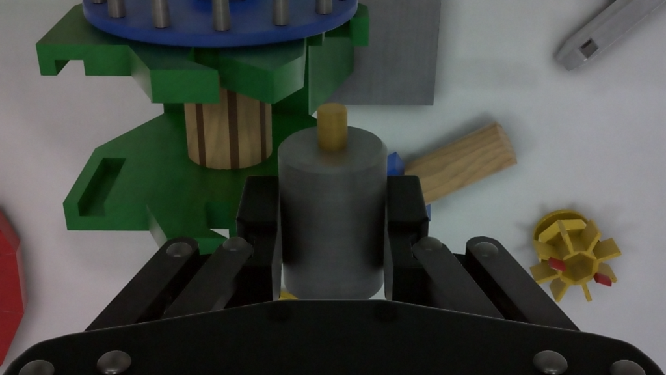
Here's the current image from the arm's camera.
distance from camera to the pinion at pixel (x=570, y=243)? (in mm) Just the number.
329

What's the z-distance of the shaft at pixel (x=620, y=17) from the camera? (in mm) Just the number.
303

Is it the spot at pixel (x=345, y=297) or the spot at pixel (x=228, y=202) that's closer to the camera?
spot at pixel (x=345, y=297)

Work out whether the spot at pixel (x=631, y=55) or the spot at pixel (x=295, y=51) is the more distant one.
spot at pixel (x=631, y=55)

